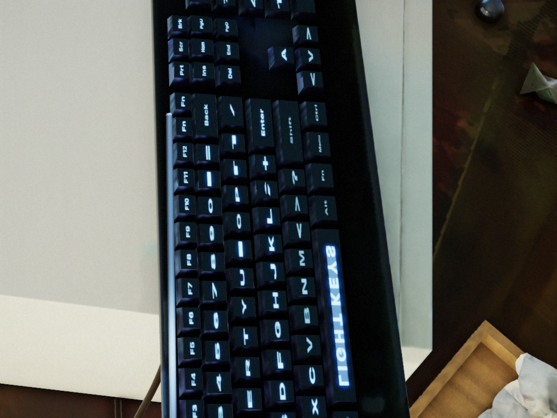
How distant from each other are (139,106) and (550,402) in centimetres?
35.6

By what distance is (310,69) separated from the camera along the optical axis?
64.5cm

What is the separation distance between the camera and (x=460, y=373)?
809mm

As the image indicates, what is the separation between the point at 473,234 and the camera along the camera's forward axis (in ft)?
2.875

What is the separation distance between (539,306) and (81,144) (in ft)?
1.333

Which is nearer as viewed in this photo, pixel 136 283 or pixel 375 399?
pixel 375 399

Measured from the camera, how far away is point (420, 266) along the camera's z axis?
663 mm

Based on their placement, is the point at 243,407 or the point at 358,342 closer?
the point at 243,407

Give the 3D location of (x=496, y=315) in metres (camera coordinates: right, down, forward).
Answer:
(0.176, 0.086, 0.845)

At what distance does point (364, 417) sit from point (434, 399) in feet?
0.818

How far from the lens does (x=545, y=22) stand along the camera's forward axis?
3.268ft

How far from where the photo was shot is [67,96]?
67.7 centimetres

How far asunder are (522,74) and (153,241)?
0.463 m

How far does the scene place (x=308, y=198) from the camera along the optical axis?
23.88 inches

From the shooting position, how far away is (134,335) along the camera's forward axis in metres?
0.650

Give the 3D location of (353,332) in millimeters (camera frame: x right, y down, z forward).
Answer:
(41, 68, 579)

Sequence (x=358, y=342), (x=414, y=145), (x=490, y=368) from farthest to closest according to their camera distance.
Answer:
1. (x=490, y=368)
2. (x=414, y=145)
3. (x=358, y=342)
